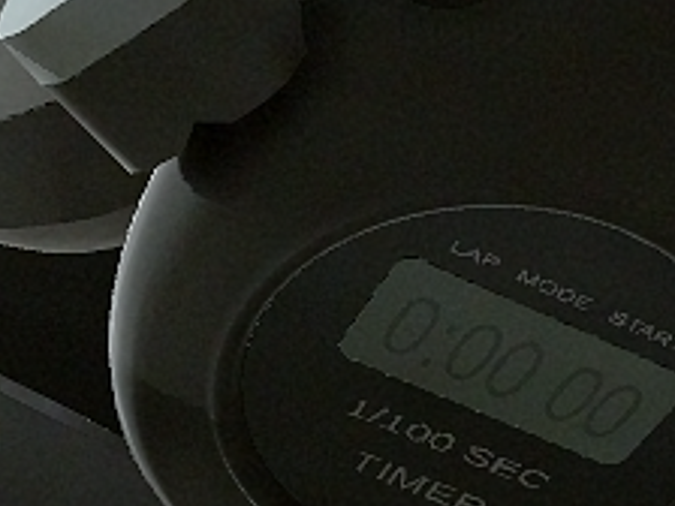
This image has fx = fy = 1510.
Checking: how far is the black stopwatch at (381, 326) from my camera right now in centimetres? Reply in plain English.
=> Along the camera's viewing axis, the black stopwatch at (381, 326) is 11.9 cm out.
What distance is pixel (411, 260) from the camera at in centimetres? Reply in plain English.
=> The distance between the lens and pixel (411, 260) is 11.5 cm.
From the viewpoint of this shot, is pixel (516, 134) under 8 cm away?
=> No.
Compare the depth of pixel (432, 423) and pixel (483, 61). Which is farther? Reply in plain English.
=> Between pixel (432, 423) and pixel (483, 61), the more distant from the lens is pixel (432, 423).
